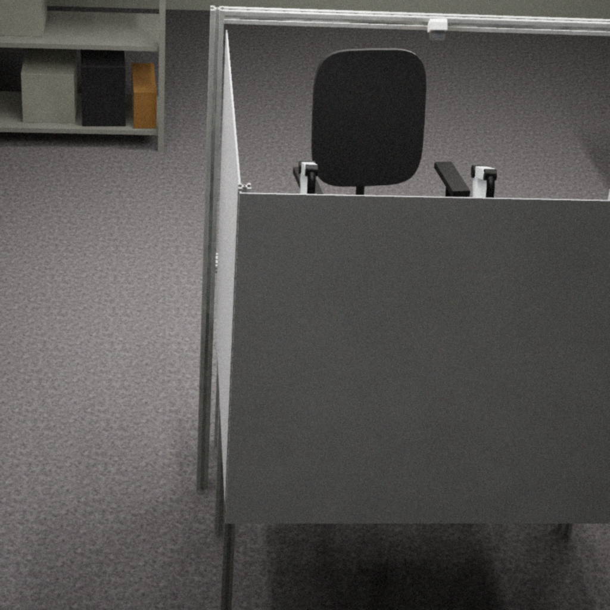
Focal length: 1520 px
[request] Find the distance between the point at <570, 369> and the camera. No need to be exact.
[reply] 3.9 metres
[request] Quick one: depth of the point at <232, 293>? No need to be exact.
[reply] 3.9 metres
[request] The point at <183, 547> is how far from the camera? No need to be exact.
[reply] 5.0 metres
[request] Could you estimate how far the point at <532, 542> is from the camera? No need to be exact.
[reply] 5.2 metres
[request] distance from camera to the point at <52, 519>? No need to be exact.
[reply] 5.1 metres
